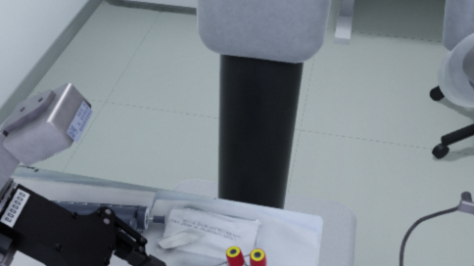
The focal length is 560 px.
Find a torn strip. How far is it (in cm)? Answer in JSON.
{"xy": [178, 236], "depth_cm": 64.9}
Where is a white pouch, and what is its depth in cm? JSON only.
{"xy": [248, 232], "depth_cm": 65.6}
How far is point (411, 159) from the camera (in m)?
1.918
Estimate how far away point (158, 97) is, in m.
2.178
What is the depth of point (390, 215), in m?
1.739
